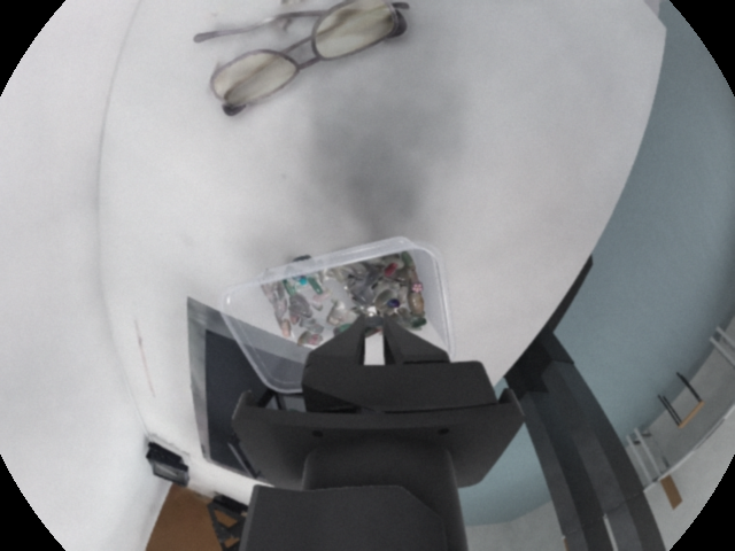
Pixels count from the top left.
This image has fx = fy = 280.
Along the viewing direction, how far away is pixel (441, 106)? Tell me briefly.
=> Its depth is about 17.2cm.
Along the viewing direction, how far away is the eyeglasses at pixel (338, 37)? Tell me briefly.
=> Its depth is about 13.1cm.
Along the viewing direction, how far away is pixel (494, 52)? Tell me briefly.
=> Its depth is about 14.8cm.
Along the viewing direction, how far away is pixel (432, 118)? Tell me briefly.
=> Its depth is about 17.6cm.
